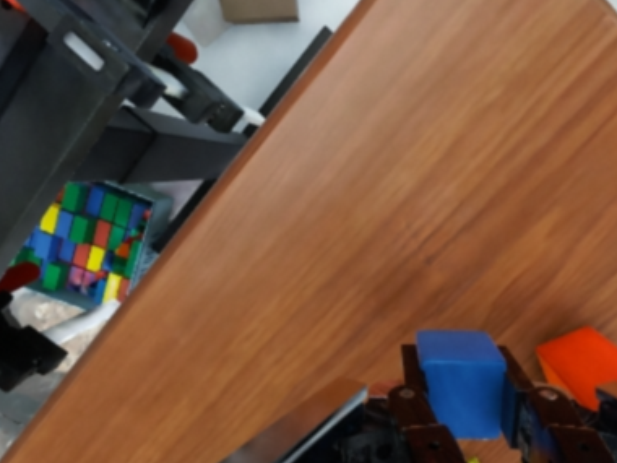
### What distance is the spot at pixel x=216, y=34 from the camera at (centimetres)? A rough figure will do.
93 centimetres.

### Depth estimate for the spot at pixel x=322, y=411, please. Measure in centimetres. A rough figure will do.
10 centimetres.

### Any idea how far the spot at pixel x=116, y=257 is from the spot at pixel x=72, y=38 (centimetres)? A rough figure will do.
88 centimetres.

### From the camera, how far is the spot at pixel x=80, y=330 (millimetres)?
434 millimetres.

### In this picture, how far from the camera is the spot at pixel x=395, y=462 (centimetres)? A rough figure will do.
11 centimetres.

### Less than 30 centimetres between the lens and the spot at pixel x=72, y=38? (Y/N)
Y.

